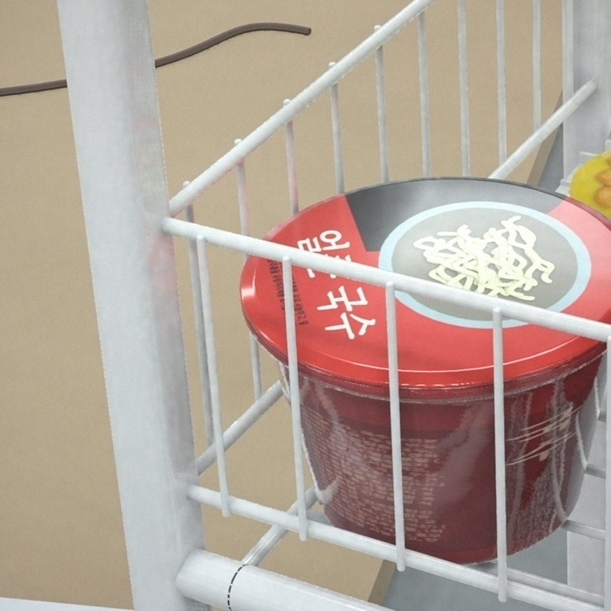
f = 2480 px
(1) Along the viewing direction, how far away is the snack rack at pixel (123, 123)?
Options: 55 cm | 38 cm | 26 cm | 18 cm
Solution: 55 cm
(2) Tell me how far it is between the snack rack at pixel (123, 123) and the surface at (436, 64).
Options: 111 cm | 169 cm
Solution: 111 cm
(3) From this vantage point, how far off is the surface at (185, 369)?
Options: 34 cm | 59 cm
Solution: 59 cm
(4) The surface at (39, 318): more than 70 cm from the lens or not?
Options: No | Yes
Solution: Yes
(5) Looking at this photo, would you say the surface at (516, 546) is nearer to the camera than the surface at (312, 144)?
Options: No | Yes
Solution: Yes
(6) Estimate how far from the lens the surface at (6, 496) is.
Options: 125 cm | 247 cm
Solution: 125 cm
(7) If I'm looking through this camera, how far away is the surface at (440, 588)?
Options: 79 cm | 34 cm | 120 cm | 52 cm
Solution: 120 cm
